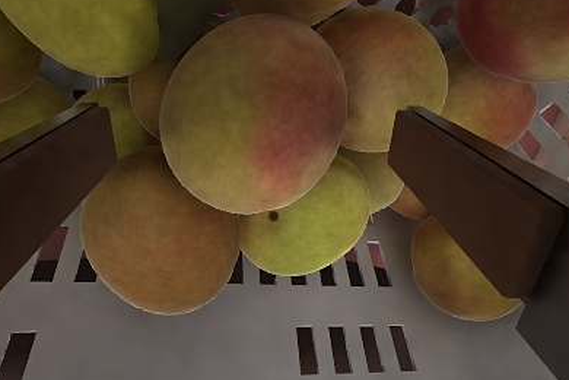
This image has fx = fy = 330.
The lateral offset of the peach at x=56, y=0 from the gripper fingertips is 5.0cm left.
The distance separating the spot at x=94, y=40 from the fingertips is 5.3cm.
Aligning the TCP with the spot at x=380, y=21 requires a shift to the right.
The distance from the fingertips to the spot at x=69, y=48 is 5.9cm.
